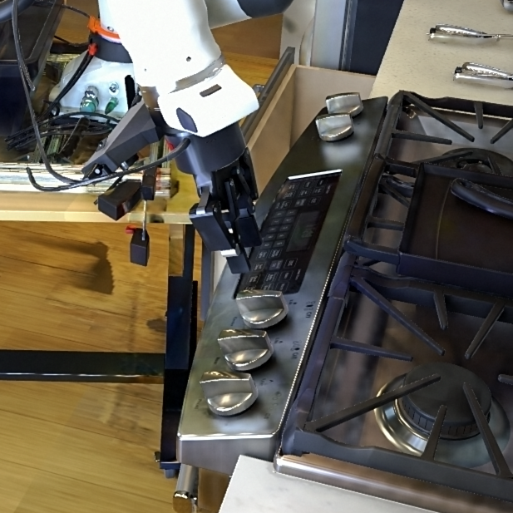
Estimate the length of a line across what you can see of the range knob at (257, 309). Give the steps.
Physical size ≈ 5.5 cm
Endpoints: (239, 311), (287, 307)
Apparent size = √((287 − 239)² + (311 − 307)²) = 48 px
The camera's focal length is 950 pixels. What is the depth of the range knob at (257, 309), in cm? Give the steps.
Depth = focal length × physical size ÷ apparent size = 950 × 5.5 ÷ 48 = 108.9 cm
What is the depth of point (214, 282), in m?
1.845
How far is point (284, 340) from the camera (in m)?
1.020
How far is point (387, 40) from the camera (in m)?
2.149
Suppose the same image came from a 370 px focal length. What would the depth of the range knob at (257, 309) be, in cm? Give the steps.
Depth = focal length × physical size ÷ apparent size = 370 × 5.5 ÷ 48 = 42.4 cm
